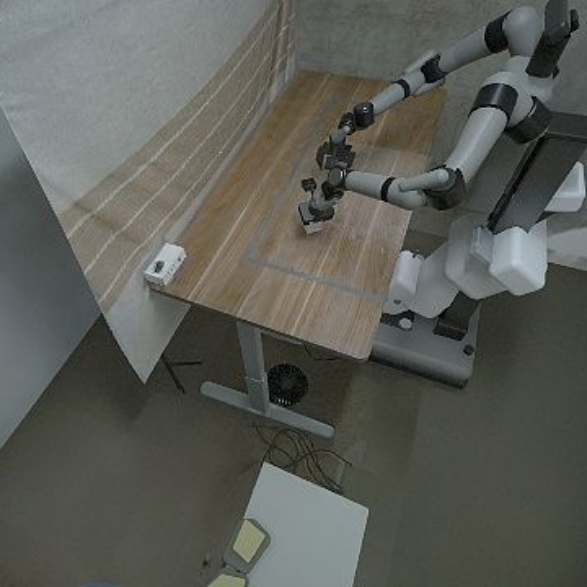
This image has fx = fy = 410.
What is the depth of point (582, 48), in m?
1.56
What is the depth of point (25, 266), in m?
1.76
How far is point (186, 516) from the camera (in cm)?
170.1
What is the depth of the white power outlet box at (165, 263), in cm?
137.9
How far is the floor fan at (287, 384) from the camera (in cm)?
202.1
